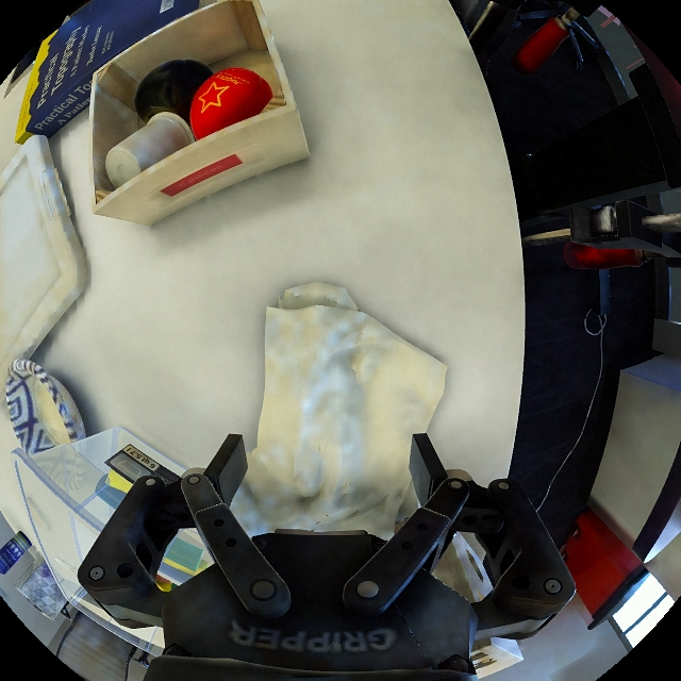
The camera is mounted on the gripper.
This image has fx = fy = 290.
Input: If I'm looking through this camera, how far away is the surface at <490, 77>?
Output: 29.3 inches
Input: If I'm looking through this camera, how far away is the surface at <514, 552>?
Output: 2.5 inches
Input: If I'm looking through this camera, how far away is the surface at <565, 495>?
Output: 44.8 inches
Input: If I'm looking through this camera, how far away is the surface at <127, 194>?
Output: 4.7 inches
Input: If I'm looking through this camera, how far away is the surface at <144, 251>?
Output: 7.2 inches
Input: If I'm looking through this camera, how far away is the surface at <584, 402>?
Output: 40.2 inches
